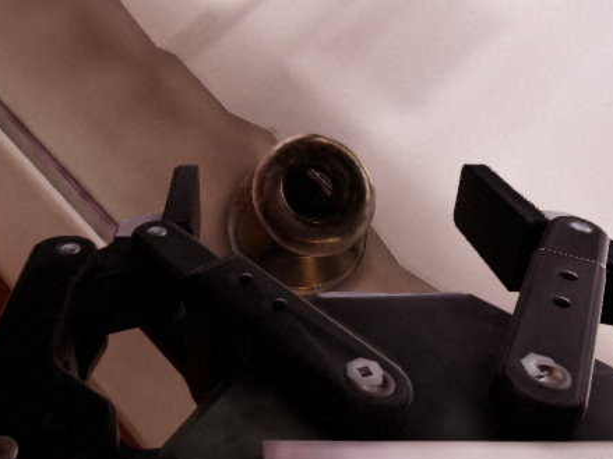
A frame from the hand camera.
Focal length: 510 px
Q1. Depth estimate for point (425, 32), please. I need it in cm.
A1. 26.6 cm

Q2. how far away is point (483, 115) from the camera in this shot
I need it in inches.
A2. 10.1 in

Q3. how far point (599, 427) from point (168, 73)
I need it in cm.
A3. 23.7 cm

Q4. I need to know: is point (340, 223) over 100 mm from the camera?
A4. yes

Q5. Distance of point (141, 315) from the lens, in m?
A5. 0.113 m

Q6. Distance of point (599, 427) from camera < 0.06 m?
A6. no

